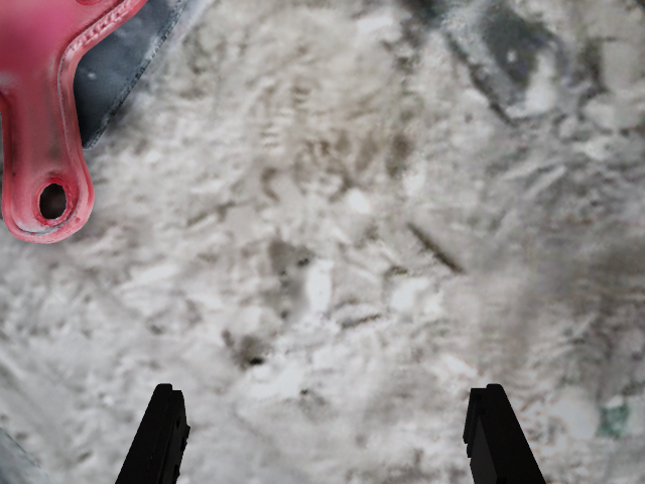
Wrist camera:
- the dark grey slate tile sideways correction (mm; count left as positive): +89
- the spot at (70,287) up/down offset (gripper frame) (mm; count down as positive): +35
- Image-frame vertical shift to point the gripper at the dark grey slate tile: up
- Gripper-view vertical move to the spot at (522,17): up
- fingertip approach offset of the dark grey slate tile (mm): 152
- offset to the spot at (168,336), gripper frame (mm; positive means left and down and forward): +64, +54, +93
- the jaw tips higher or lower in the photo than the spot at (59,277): lower
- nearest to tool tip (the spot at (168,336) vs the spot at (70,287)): spot at (168,336)
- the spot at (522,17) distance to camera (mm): 258
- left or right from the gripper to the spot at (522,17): right
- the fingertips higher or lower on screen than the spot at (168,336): lower
